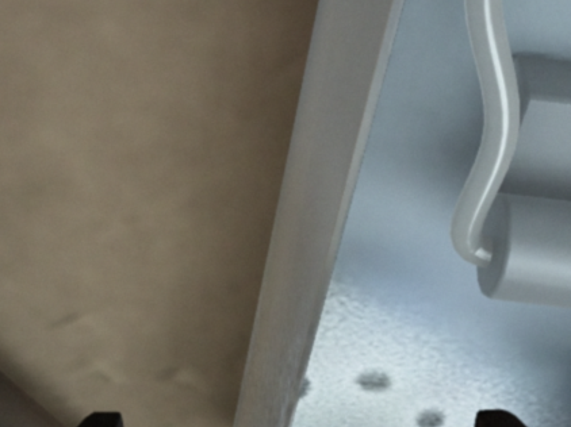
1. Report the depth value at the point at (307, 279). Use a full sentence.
The estimated depth of the point at (307, 279) from the camera is 201 mm.
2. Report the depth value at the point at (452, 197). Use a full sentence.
The estimated depth of the point at (452, 197) from the camera is 242 mm.
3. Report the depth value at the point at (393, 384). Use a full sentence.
The estimated depth of the point at (393, 384) from the camera is 278 mm.
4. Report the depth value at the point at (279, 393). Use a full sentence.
The estimated depth of the point at (279, 393) from the camera is 220 mm.
